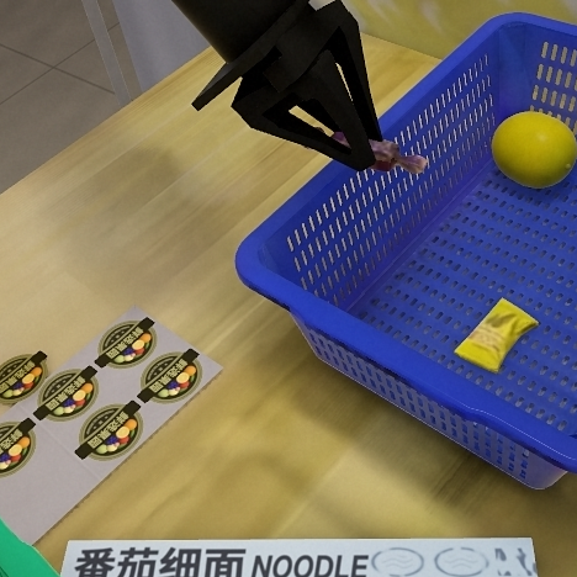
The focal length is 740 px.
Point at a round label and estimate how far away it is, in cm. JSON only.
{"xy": [21, 386], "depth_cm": 57.4}
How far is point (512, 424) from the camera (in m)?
0.37
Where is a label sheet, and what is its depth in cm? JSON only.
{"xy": [32, 440], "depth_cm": 54.3}
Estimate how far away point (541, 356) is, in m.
0.52
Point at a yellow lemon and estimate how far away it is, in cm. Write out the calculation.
Location: (523, 152)
Endpoints: (495, 130), (571, 168)
Size in pixels = sqrt((571 - 495)^2 + (168 - 130)^2) = 85 px
Physical size ≈ 6.9 cm
Depth = focal length * physical size / size in pixels = 740 * 6.9 / 85 = 60.1 cm
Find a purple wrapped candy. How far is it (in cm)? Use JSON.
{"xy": [392, 154], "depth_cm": 45.8}
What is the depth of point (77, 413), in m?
0.55
